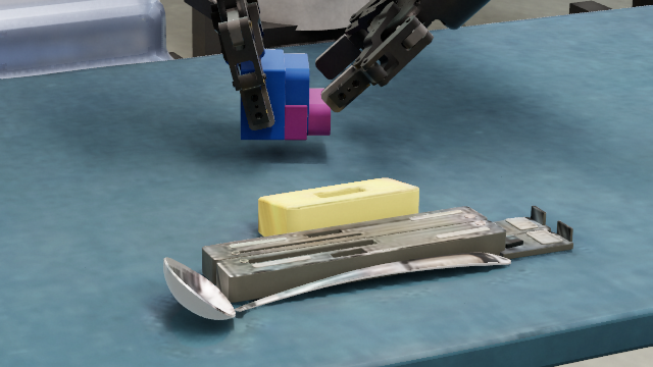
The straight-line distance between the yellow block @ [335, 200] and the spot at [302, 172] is 18cm.
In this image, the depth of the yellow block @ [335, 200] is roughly 142cm.
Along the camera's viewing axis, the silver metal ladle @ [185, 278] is 134cm out.
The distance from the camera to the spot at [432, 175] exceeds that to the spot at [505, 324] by 28cm.
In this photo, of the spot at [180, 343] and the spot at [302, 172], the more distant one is the spot at [302, 172].
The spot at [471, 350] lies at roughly 128cm from the camera.
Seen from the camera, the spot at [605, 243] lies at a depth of 146cm.
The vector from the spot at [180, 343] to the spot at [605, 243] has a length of 37cm.
